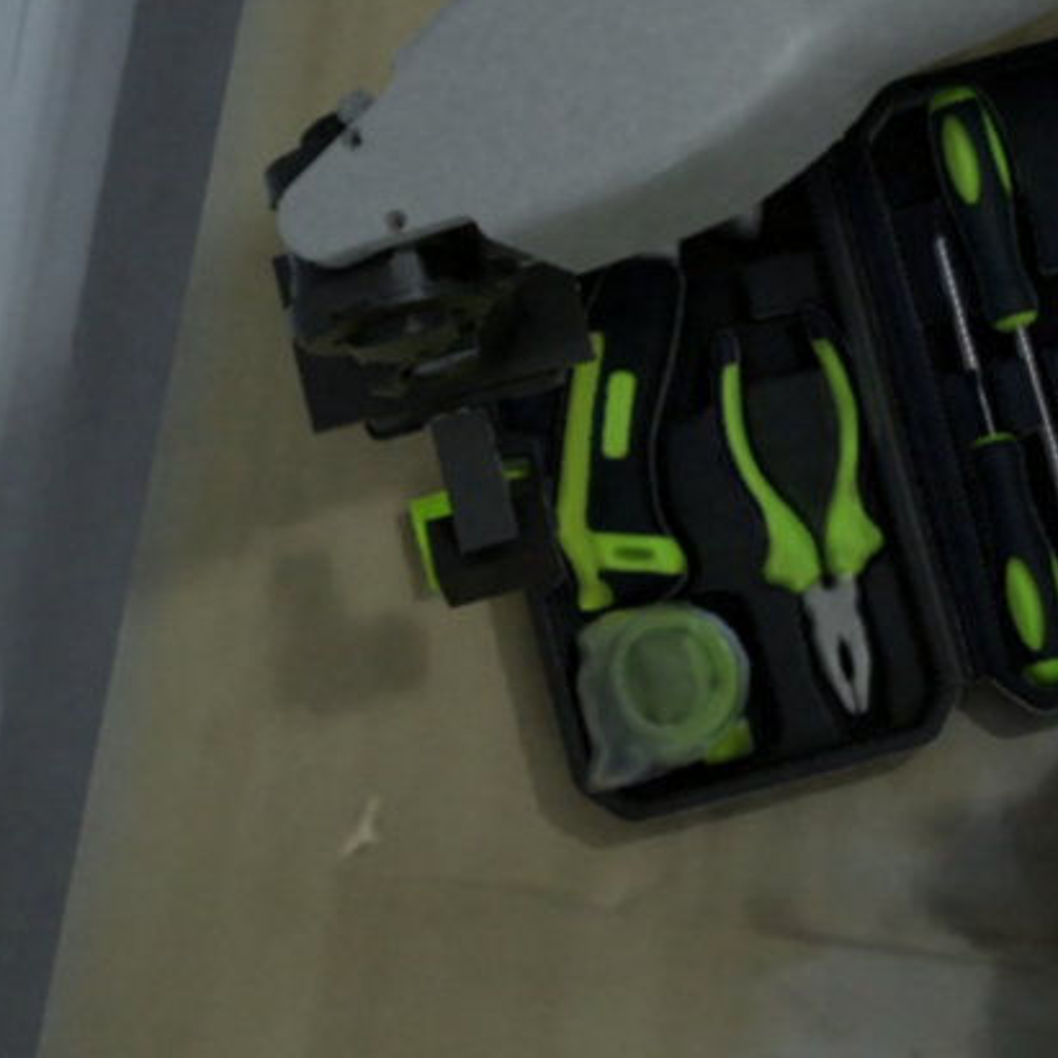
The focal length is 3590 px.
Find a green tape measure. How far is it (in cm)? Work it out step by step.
Location: (675, 655)
Edges: (579, 700), (748, 687)
Span in the image = √((748 − 579)² + (700 − 687)²) = 169 px
Actual span ≈ 6.3 cm
Distance from the camera = focal length × actual span ÷ span in the image = 3590 × 6.3 ÷ 169 = 133.8 cm
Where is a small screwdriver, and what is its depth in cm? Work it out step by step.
Location: (1038, 580)
Edges: (938, 213), (1055, 682)
Span in the image = √((1055 − 938)² + (682 − 213)²) = 483 px
Actual span ≈ 18.6 cm
Distance from the camera = focal length × actual span ÷ span in the image = 3590 × 18.6 ÷ 483 = 138.2 cm
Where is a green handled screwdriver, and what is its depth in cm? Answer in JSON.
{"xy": [1015, 307], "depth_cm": 136.2}
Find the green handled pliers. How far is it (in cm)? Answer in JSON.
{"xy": [845, 534], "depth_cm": 135.5}
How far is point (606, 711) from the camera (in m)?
1.33
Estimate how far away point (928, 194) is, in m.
1.39
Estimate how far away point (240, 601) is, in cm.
137.6
